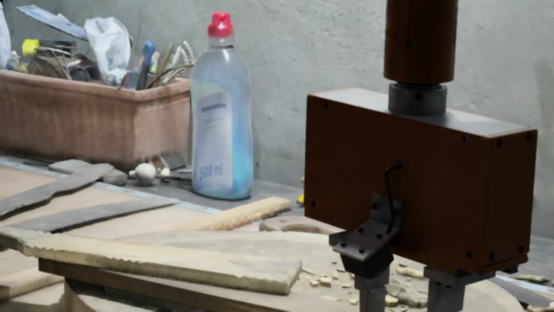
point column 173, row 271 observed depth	120 centimeters
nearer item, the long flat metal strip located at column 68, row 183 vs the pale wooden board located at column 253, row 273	The pale wooden board
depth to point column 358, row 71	171 centimeters
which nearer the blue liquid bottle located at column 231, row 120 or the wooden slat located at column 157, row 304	The wooden slat
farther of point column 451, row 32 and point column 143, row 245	Point column 143, row 245
